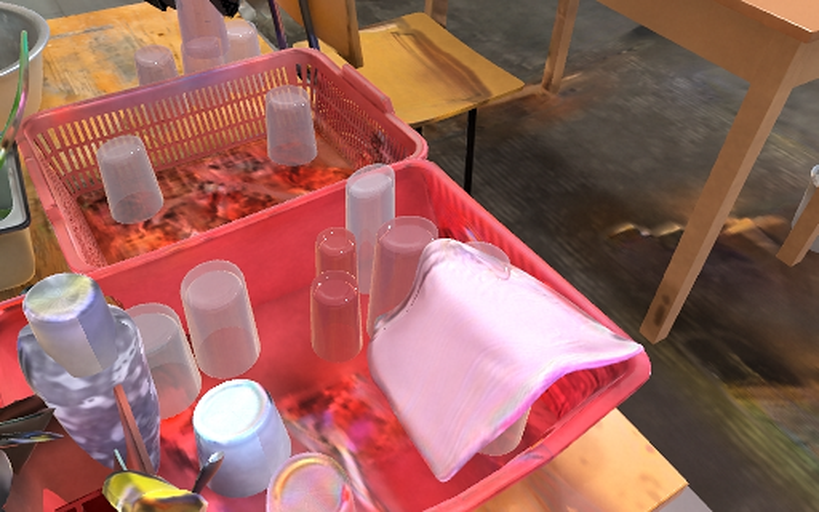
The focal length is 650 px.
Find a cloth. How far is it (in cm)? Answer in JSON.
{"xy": [506, 354], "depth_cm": 47.4}
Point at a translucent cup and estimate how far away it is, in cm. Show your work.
Pixel: (195, 20)
Edge pixels: (180, 32), (225, 24)
Size in pixels = √((225 - 180)² + (32 - 24)²) = 46 px
True size ≈ 5.3 cm
Distance = focal length · true size / size in pixels = 650 · 5.3 / 46 = 74.9 cm
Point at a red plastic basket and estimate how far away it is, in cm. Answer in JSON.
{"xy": [221, 192], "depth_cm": 82.2}
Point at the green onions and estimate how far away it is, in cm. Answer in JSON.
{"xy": [11, 122], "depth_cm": 70.9}
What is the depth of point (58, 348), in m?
0.392
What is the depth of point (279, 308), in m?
0.684
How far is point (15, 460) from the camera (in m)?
0.401
